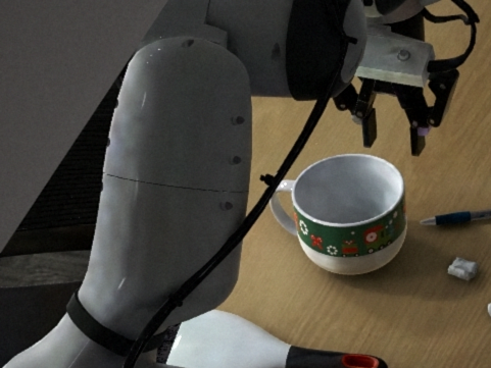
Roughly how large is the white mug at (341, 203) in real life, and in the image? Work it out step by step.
Real size ≈ 13.5 cm
Edge pixels: (319, 161), (377, 269)
Apparent size = √((377 − 319)² + (269 − 161)²) = 123 px
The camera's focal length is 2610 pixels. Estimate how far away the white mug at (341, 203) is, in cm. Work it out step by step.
Depth = focal length × real size / apparent size = 2610 × 13.5 / 123 = 286.5 cm
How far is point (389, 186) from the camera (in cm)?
279.9
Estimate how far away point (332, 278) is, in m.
2.785
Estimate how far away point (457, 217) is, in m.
2.828
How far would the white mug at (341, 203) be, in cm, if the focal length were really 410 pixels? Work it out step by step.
Depth = focal length × real size / apparent size = 410 × 13.5 / 123 = 45.0 cm
